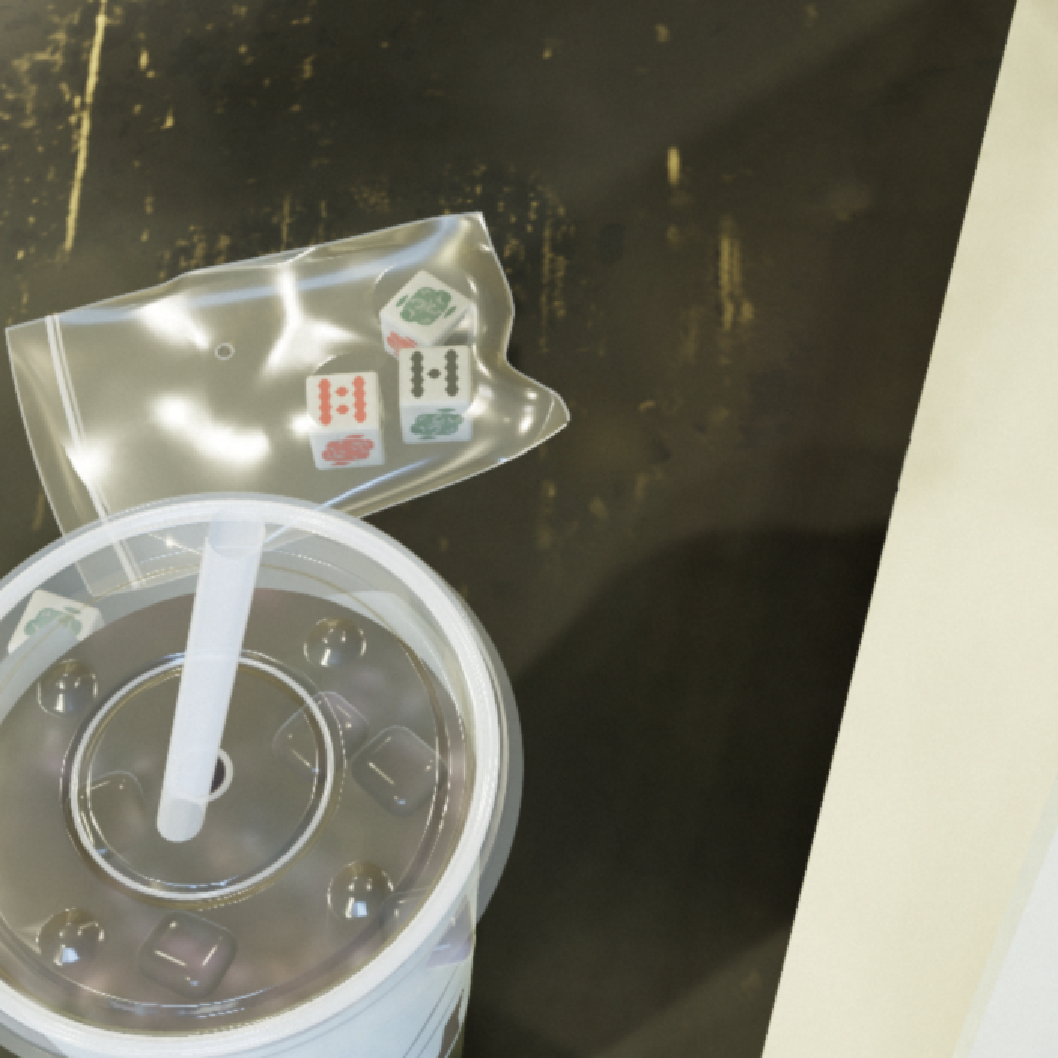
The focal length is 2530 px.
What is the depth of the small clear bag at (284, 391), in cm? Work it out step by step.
Physical size ≈ 11.0 cm
Endpoints: (31, 448), (508, 342)
Size in the image = √((508 − 31)² + (448 − 342)²) = 489 px
Depth = focal length × physical size ÷ size in the image = 2530 × 11.0 ÷ 489 = 56.9 cm
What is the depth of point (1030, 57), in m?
0.50
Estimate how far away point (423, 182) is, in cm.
61.0
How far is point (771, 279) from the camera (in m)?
0.59
